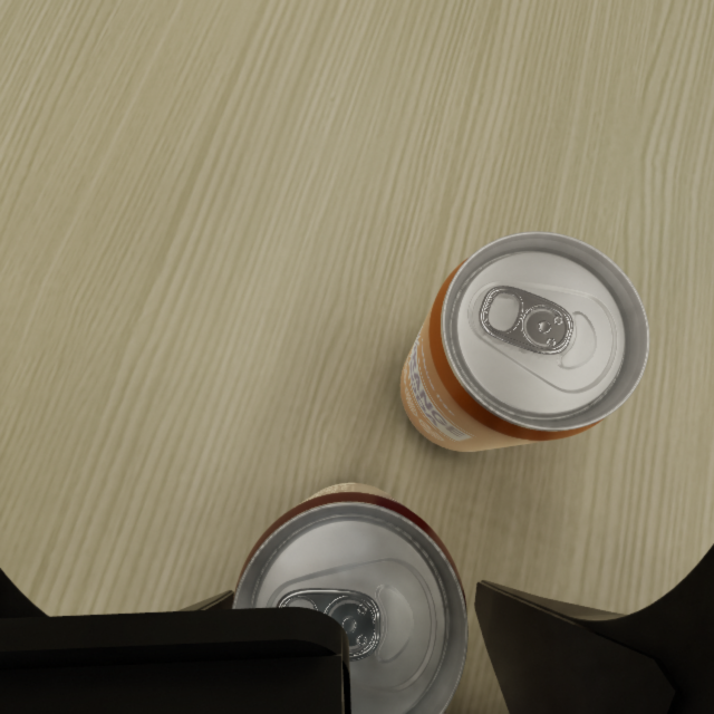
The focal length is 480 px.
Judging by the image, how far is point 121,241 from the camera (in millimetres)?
243

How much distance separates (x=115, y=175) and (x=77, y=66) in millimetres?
74

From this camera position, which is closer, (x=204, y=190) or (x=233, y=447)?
(x=233, y=447)

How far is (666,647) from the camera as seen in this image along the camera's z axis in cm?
6.7

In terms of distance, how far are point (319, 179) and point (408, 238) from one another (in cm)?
5.7

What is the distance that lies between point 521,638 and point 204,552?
0.143 metres

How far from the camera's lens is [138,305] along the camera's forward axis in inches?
9.27

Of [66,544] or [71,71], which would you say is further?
[71,71]

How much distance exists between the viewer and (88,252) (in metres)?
0.242

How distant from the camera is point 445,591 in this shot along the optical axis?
0.381 ft

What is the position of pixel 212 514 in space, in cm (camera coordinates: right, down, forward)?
(-6.4, 7.0, 21.4)

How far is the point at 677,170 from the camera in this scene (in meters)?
0.254

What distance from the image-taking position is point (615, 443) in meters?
0.222

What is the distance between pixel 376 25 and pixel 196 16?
10.2 cm

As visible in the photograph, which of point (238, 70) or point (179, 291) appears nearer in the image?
point (179, 291)

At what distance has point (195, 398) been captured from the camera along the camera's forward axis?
0.739 ft

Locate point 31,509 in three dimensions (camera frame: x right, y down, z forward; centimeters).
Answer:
(-14.4, 6.7, 21.4)
